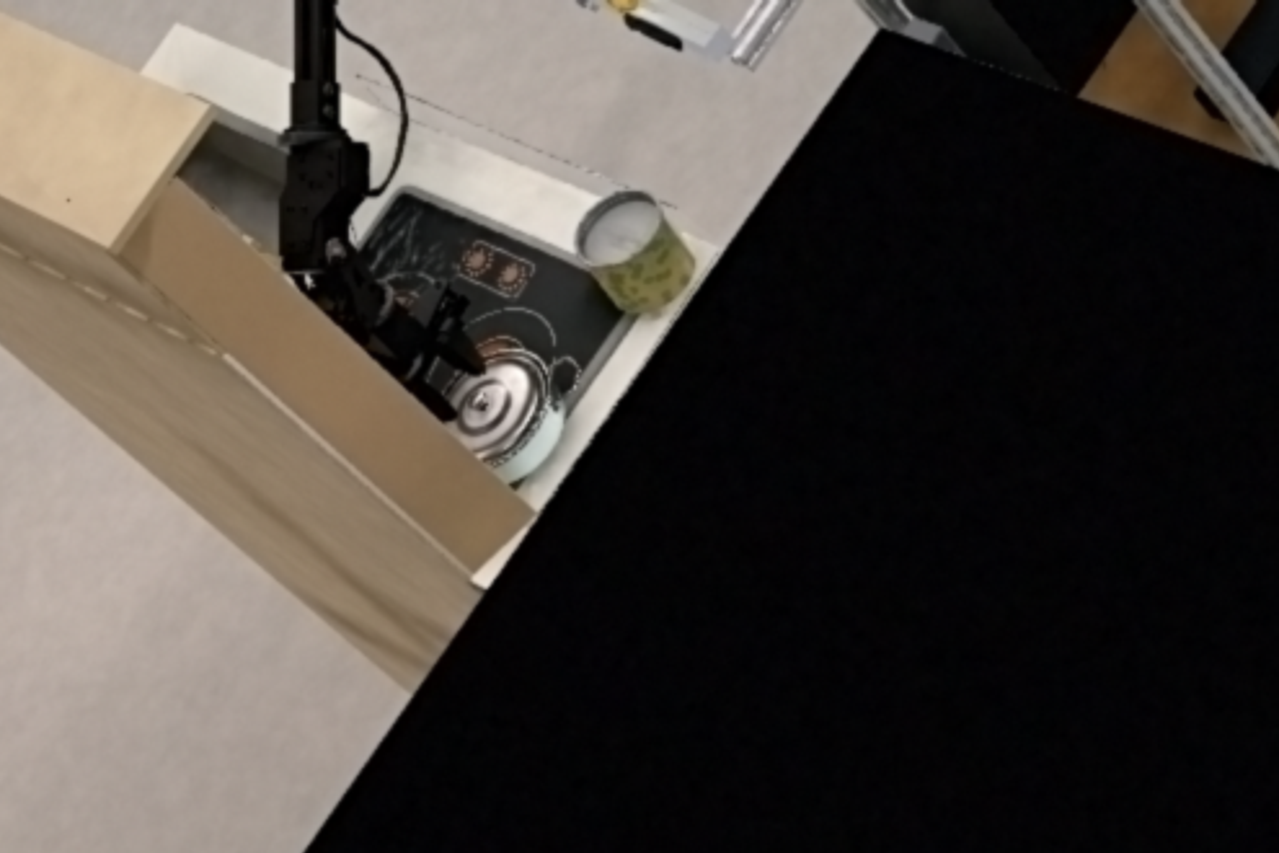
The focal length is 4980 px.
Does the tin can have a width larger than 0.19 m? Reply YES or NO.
NO
